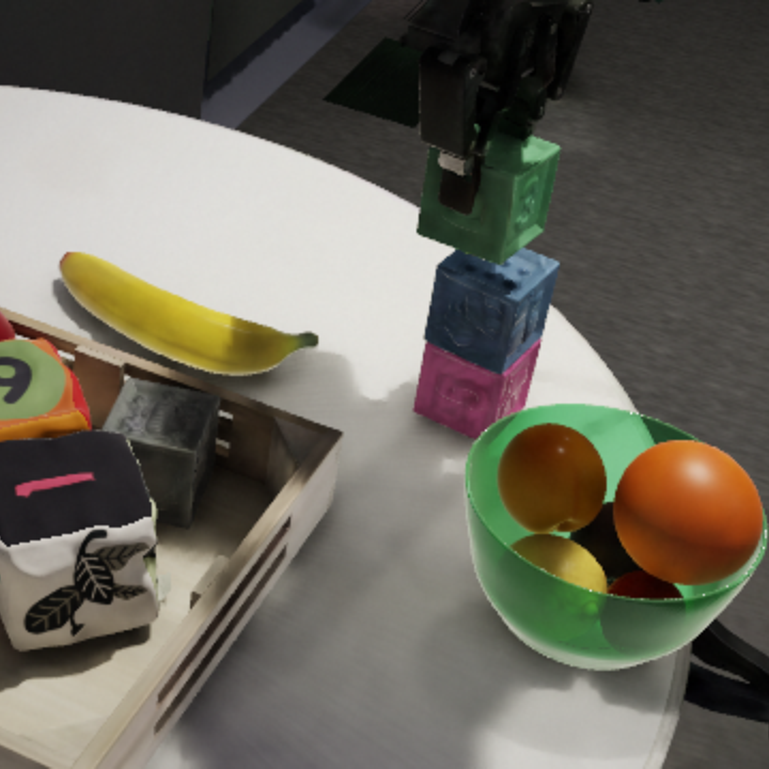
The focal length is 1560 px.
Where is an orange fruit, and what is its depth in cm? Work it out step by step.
Position in the image: (663, 522)
Edges: (613, 512), (762, 512)
Span in the image = 762 - 613 = 149 px
Physical span ~ 7.0 cm
Distance from the camera = focal length * physical span / span in the image = 1560 * 7.0 / 149 = 73.3 cm
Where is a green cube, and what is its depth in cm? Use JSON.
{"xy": [496, 231], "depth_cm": 84.5}
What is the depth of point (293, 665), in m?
0.783
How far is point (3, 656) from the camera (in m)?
0.764
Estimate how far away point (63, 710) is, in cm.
74.0
